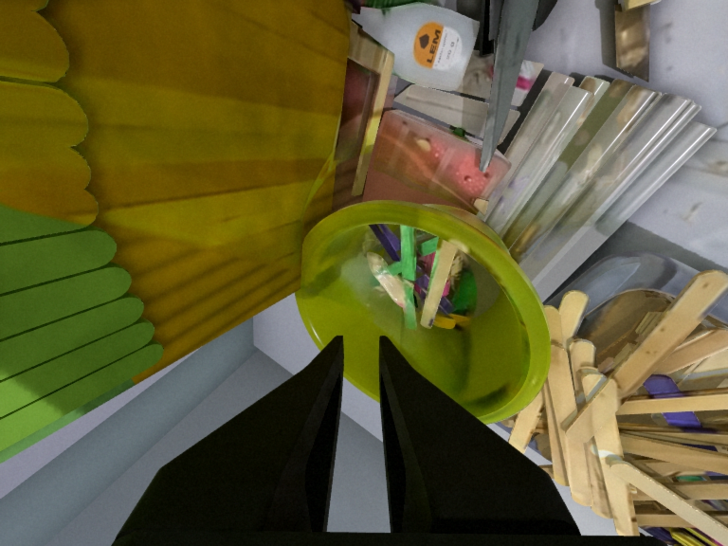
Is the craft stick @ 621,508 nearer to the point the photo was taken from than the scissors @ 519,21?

no

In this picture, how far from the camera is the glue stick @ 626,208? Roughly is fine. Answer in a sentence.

The distance between the lens and the glue stick @ 626,208 is 14cm.

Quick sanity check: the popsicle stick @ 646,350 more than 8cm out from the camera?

yes

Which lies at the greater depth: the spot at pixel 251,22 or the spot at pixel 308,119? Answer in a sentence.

Of the spot at pixel 251,22 and the spot at pixel 308,119, the more distant from the viewpoint is the spot at pixel 308,119.

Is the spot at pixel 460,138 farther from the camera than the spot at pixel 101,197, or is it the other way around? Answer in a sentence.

Ranking the spot at pixel 460,138 and the spot at pixel 101,197 by depth, the farther comes out as the spot at pixel 460,138.

